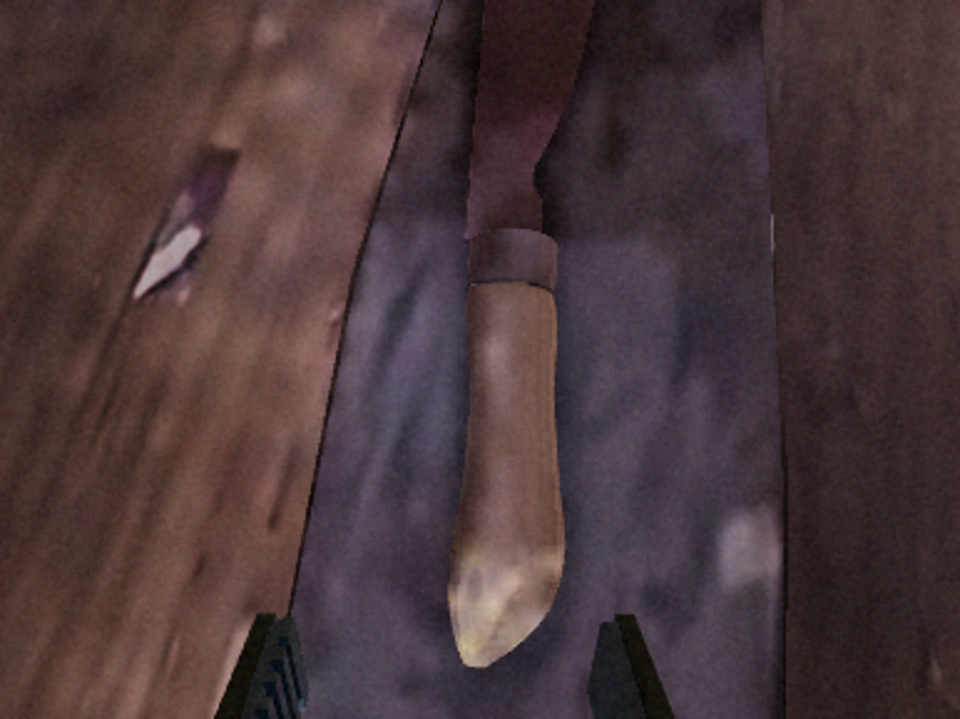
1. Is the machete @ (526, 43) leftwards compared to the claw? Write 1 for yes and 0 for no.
0
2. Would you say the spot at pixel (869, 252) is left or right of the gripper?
Hmm, right.
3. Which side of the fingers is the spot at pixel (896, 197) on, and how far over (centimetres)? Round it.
Around 29 centimetres to the right.
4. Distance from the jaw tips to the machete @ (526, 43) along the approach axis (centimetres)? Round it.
I'd say 21 centimetres.
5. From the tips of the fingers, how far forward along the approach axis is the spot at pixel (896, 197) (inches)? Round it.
The spot at pixel (896, 197): 11 inches.
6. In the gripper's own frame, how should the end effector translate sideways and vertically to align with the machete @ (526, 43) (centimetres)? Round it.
The gripper should go 4 centimetres to the right and 12 centimetres up.
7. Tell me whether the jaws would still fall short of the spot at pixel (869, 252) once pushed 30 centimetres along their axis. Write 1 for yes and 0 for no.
0
